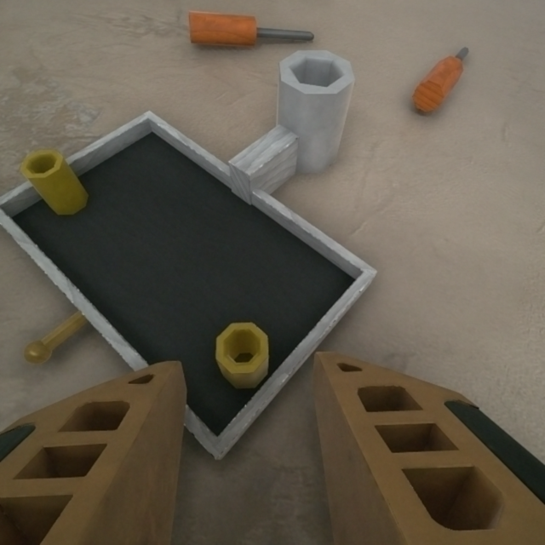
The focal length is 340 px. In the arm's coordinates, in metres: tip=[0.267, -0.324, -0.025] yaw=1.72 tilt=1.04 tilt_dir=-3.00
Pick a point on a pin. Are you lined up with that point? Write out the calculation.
Pin: pixel (219, 24)
Going straight down, the gripper lands at: (249, 386)
Offset right in the image ≈ -0.012 m
Offset up in the image ≈ 0.208 m
Image right, in the arm's axes = (cos(yaw), sin(yaw)) = (cos(1.72), sin(1.72)) = (-0.149, 0.989)
Image up, in the arm's axes = (-sin(yaw), cos(yaw)) = (-0.989, -0.149)
Move = offset right · image right + offset up · image up = -0.012 · (-0.149, 0.989) + 0.208 · (-0.989, -0.149) = (-0.204, -0.043) m
Target = tip + move = (0.267, -0.324) + (-0.204, -0.043) = (0.063, -0.367) m
Distance to move = √((-0.204)² + (-0.043)²) = 0.208 m
Lined up (within 0.02 m)? 0.208 ≥ 0.02, so no
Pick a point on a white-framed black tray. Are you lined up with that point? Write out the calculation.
White-framed black tray: pixel (214, 243)
Going straight down, the gripper lands at: (249, 386)
Offset right in the image ≈ -0.013 m
Offset up in the image ≈ 0.059 m
Image right, in the arm's axes = (cos(yaw), sin(yaw)) = (cos(1.72), sin(1.72)) = (-0.149, 0.989)
Image up, in the arm's axes = (-sin(yaw), cos(yaw)) = (-0.989, -0.149)
Move = offset right · image right + offset up · image up = -0.013 · (-0.149, 0.989) + 0.059 · (-0.989, -0.149) = (-0.056, -0.022) m
Target = tip + move = (0.267, -0.324) + (-0.056, -0.022) = (0.211, -0.346) m
Distance to move = √((-0.056)² + (-0.022)²) = 0.060 m
Lined up (within 0.02 m)? 0.060 ≥ 0.02, so no
